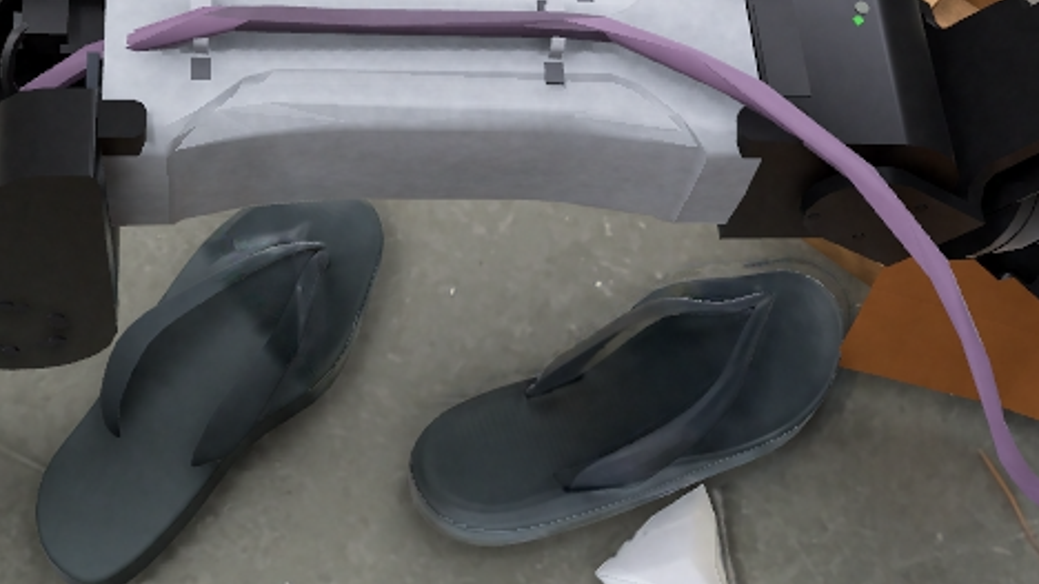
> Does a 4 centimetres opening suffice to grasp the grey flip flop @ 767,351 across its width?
no
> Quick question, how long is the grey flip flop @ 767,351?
approximately 24.8 centimetres
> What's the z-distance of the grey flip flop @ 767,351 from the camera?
approximately 87.5 centimetres
